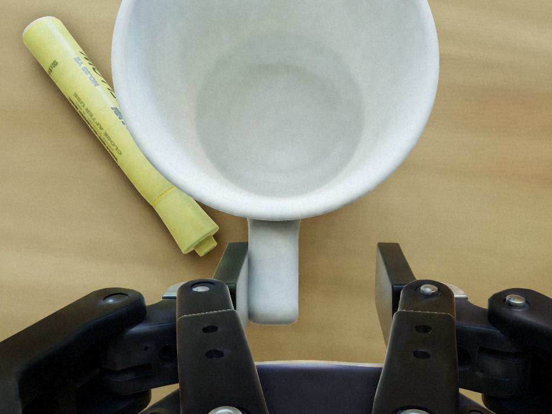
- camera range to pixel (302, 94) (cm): 24
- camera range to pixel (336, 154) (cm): 24
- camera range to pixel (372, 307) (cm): 24
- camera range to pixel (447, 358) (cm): 9
